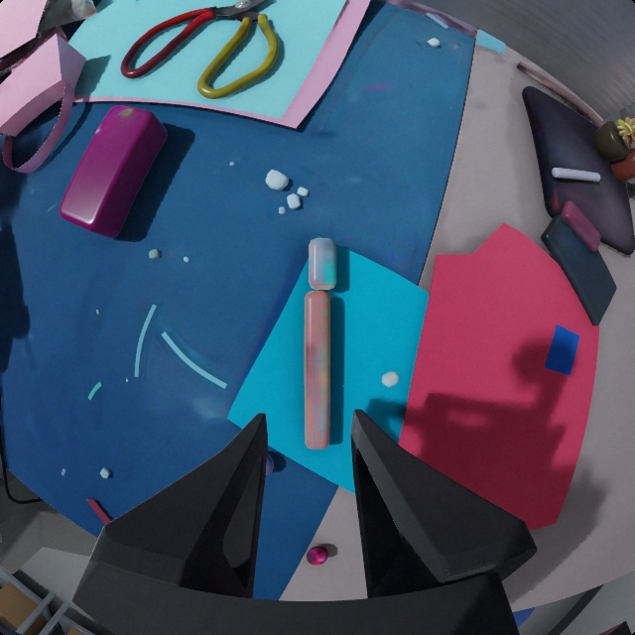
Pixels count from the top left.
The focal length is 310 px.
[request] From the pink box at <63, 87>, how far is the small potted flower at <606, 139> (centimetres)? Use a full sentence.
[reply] Measured point to point, the pink box at <63, 87> and the small potted flower at <606, 139> are 48.2 centimetres apart.
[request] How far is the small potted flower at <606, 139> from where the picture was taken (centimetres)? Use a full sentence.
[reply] Along the camera's viewing axis, the small potted flower at <606, 139> is 15.5 centimetres out.
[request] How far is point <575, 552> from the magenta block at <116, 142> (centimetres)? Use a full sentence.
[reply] The vector from point <575, 552> to the magenta block at <116, 142> has a length of 59.5 centimetres.
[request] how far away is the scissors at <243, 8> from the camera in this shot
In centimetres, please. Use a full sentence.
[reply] The depth of the scissors at <243, 8> is 16.4 centimetres.
